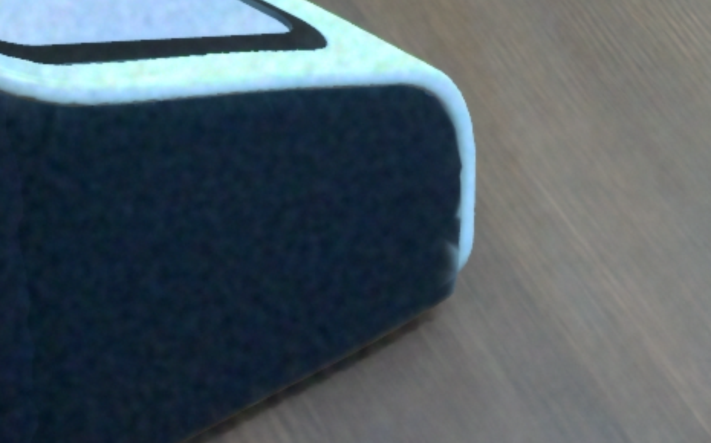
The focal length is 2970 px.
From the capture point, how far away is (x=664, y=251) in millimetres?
542

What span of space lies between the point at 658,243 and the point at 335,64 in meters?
0.105

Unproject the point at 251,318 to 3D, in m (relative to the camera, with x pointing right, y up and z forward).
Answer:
(-0.017, -0.015, 0.473)

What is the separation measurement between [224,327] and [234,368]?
1.2 centimetres

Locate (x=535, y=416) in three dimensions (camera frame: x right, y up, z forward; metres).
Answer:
(0.030, -0.033, 0.500)

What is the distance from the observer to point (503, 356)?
0.514m

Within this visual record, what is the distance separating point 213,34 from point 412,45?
12.0cm

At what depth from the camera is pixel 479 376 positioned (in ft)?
1.669

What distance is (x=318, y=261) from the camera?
47.9 centimetres

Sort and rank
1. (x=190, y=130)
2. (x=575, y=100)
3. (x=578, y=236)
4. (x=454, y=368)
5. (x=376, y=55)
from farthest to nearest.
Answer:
1. (x=575, y=100)
2. (x=578, y=236)
3. (x=454, y=368)
4. (x=376, y=55)
5. (x=190, y=130)

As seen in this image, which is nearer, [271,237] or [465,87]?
[271,237]

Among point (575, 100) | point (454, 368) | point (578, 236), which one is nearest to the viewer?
point (454, 368)

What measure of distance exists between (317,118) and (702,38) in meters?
0.166

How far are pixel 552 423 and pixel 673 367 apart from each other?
0.090ft

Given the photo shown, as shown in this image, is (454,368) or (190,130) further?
(454,368)

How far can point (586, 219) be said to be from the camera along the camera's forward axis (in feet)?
1.805

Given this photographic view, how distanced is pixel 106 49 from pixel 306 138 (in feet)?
0.137

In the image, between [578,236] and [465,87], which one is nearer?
[578,236]

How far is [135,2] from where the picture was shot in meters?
0.496

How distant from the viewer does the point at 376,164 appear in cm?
47.8

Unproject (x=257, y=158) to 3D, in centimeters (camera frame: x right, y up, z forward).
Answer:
(-1.5, 1.0, 45.4)

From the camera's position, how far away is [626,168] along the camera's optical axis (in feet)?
1.853

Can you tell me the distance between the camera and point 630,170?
1.852 feet
